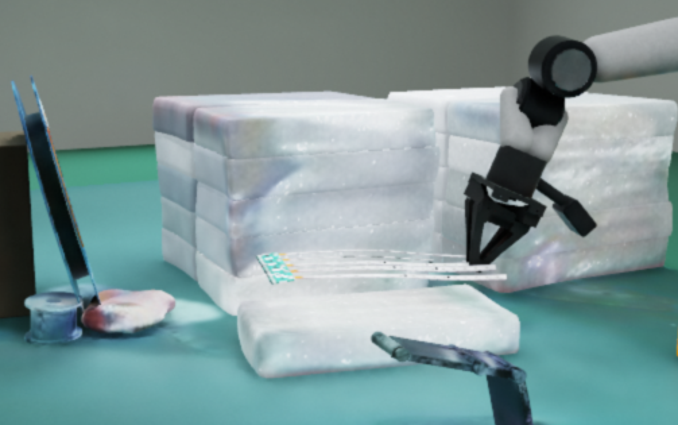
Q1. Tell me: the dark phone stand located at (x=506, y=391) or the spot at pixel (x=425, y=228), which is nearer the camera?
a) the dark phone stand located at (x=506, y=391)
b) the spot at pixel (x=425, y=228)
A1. a

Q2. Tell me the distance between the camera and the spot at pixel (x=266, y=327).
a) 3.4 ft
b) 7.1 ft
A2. a

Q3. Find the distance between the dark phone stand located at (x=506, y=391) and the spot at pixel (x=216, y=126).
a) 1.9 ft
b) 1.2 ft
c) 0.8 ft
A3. a

